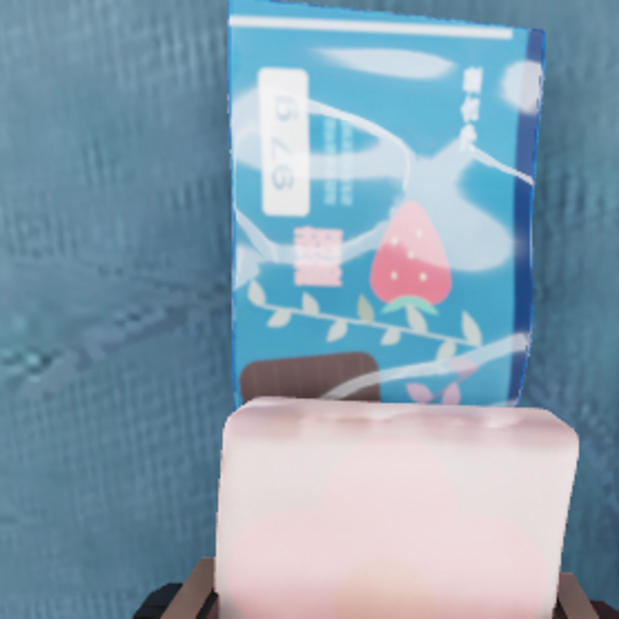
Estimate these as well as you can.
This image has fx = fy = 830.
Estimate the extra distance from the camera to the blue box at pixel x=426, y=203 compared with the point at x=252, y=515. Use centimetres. 2.1
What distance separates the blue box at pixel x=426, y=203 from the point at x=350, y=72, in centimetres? 2.6
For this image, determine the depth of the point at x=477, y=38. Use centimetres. 14.8
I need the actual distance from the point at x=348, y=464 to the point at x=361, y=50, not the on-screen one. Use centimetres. 7.2
